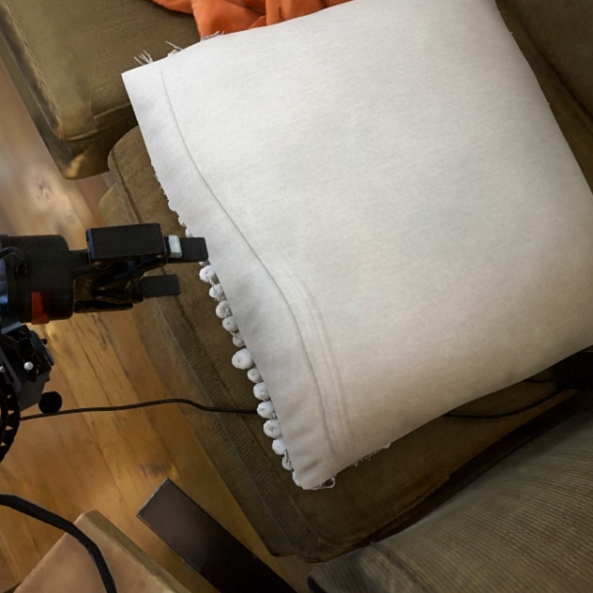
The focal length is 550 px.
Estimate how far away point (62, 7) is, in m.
0.668
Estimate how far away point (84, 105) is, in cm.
63.5
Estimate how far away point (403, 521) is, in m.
0.623
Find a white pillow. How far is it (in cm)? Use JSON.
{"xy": [485, 261], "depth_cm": 47.7}
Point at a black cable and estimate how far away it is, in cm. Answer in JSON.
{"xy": [129, 407], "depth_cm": 62.3}
